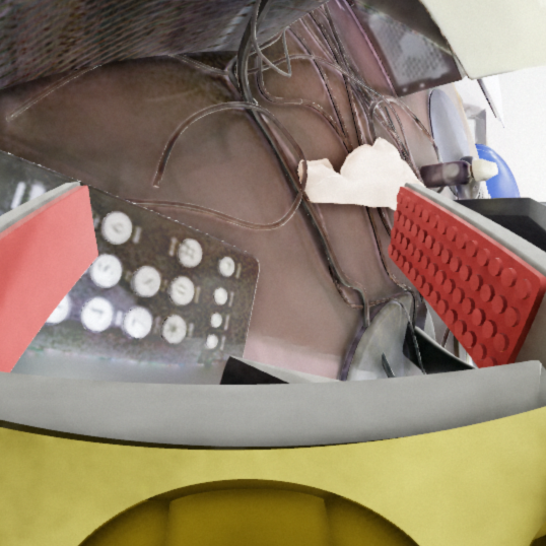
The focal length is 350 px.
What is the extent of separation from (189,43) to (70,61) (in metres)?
0.084

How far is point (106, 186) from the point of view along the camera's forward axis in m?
0.188

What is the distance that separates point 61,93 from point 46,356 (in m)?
0.155

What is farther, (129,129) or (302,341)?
(302,341)

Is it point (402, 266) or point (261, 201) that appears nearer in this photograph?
point (402, 266)

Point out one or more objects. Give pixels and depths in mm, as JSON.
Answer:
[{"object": "pale pink cloth", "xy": [378, 168], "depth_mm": 335}, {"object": "thin cable", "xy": [254, 41], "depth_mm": 178}, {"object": "dark cable", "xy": [264, 129], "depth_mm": 262}]

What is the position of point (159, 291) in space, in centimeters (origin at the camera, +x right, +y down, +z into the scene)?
(-6.0, 1.0, 17.6)

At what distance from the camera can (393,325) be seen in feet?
1.220

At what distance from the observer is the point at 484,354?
0.174ft

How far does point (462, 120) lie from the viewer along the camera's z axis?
2.124ft

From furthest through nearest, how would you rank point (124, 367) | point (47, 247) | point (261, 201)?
point (261, 201) → point (124, 367) → point (47, 247)

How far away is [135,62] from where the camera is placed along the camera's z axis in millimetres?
196

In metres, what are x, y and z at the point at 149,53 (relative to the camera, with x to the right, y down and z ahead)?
(-0.081, -0.150, 0.191)

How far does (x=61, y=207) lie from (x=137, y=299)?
4.09 inches

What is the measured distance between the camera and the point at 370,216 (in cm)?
36.0

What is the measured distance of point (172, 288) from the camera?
18.0 cm

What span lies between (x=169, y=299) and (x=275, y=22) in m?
0.210

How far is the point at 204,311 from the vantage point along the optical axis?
0.200 metres
